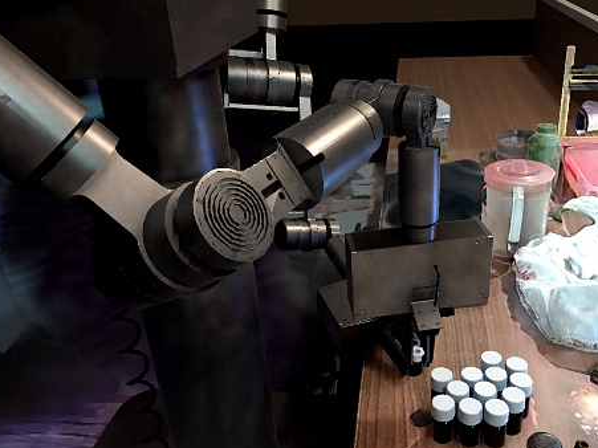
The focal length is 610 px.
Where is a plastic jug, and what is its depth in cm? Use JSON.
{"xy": [503, 218], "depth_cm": 102.4}
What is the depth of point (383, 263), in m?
0.623
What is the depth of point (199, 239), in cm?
37.7
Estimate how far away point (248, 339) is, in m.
0.828
